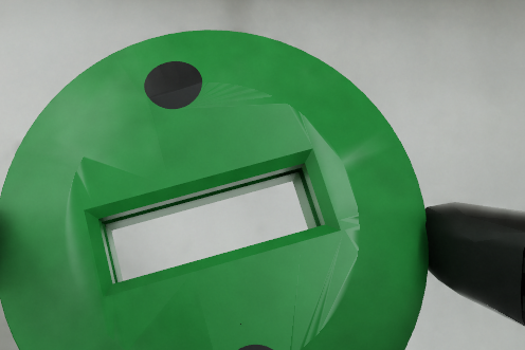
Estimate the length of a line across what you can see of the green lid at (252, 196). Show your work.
Physical size ≈ 6.4 cm
Edges: (0, 196), (422, 196)
Apparent size = 422 - 0 = 422 px
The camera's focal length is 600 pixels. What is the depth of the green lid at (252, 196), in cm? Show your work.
Depth = focal length · physical size / apparent size = 600 · 6.4 / 422 = 9.1 cm
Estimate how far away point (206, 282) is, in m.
0.083
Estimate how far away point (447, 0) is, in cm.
21.1
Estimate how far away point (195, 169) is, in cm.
8.7
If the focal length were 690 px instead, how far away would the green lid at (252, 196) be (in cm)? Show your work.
Depth = focal length · physical size / apparent size = 690 · 6.4 / 422 = 10.5 cm
